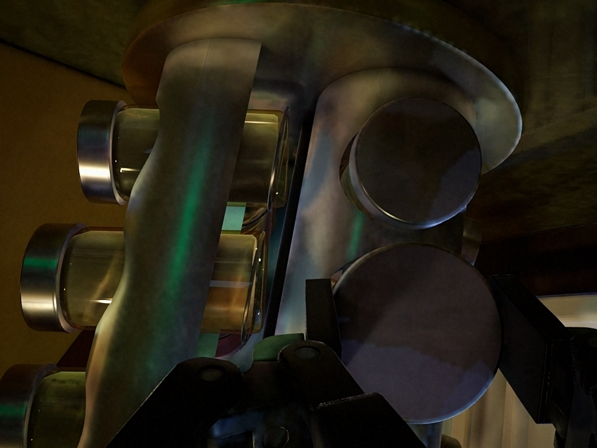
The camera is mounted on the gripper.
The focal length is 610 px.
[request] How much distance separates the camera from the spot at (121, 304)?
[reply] Roughly 8.6 inches.
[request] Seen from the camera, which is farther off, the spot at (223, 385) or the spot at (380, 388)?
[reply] The more distant is the spot at (380, 388).
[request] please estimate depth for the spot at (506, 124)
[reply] 10.6 inches or so.
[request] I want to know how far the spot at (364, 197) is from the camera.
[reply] 8.2 inches.
